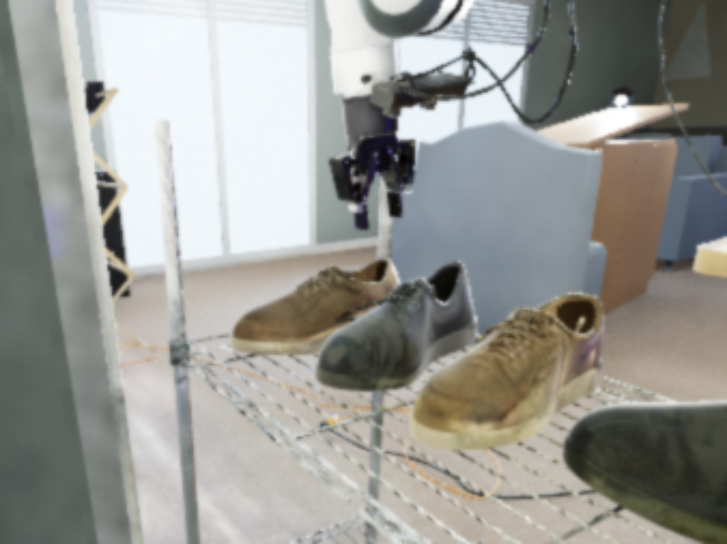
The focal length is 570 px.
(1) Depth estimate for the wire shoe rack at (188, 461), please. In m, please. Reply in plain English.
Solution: The estimated depth of the wire shoe rack at (188, 461) from the camera is 0.896m.
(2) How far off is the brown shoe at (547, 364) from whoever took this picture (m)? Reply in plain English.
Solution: In this image, the depth of the brown shoe at (547, 364) is roughly 0.552m.
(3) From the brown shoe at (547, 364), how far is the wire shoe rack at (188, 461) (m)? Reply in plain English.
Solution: The distance separating the brown shoe at (547, 364) and the wire shoe rack at (188, 461) is roughly 0.552m.
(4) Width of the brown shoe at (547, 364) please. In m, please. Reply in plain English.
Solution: A grasp on the brown shoe at (547, 364) requires a jaw opening of about 0.109m.
